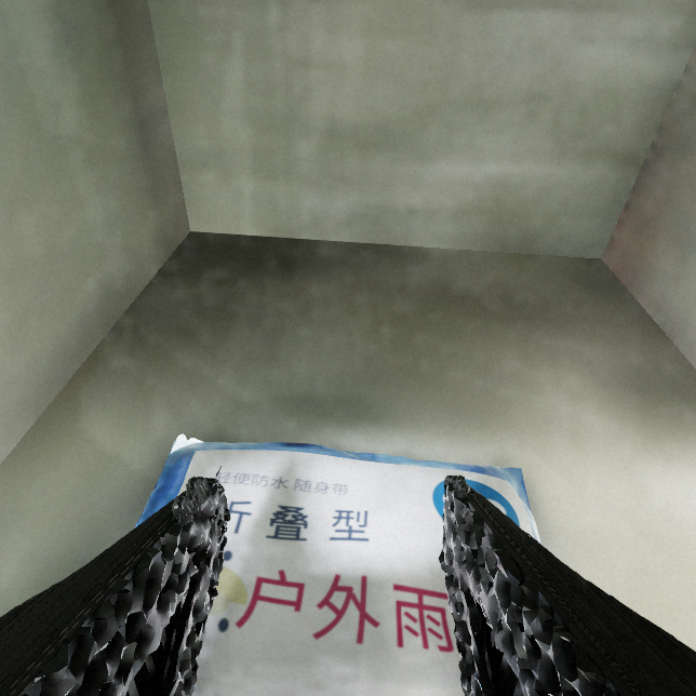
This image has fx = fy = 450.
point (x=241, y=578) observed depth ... 4.2 inches
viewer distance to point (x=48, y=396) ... 7.1 inches
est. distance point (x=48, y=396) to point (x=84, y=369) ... 0.8 inches
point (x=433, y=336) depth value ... 9.0 inches
